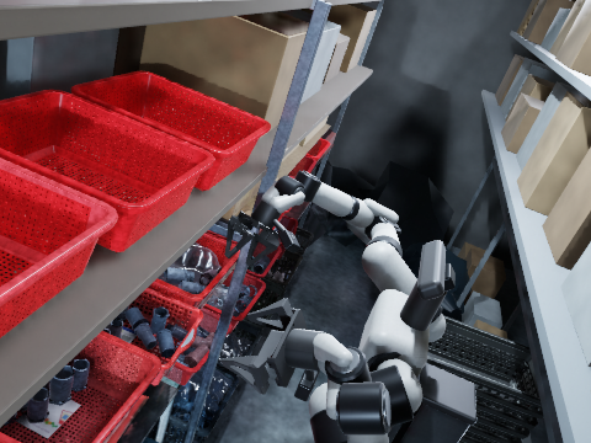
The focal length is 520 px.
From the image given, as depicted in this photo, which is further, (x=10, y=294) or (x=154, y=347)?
(x=154, y=347)

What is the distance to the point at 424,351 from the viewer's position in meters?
0.952

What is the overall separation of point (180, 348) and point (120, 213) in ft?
1.560

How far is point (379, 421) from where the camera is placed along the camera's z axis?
0.637m

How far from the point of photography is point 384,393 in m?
0.659

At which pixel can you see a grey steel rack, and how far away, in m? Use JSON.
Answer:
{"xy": [309, 49], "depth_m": 1.152}

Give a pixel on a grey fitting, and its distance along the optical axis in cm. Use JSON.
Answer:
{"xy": [165, 351], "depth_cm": 121.6}

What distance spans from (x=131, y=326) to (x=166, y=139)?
1.670 ft

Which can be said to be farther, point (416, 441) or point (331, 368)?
point (416, 441)

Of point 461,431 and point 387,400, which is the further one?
point 461,431

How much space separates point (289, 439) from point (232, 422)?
10.62 inches

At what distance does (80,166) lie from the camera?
1.009 m

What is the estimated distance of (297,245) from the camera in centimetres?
114.0

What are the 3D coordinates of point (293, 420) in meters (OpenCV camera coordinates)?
(-0.008, 0.926, 2.442)

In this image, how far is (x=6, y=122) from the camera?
905 millimetres

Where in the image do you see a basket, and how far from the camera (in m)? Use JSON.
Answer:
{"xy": [137, 94], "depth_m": 1.251}

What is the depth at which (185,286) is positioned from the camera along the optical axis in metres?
1.301

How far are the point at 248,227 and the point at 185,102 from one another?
341 mm

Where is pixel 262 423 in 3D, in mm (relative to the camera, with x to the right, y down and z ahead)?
(-146, 915, 2373)

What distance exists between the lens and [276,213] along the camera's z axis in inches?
46.13
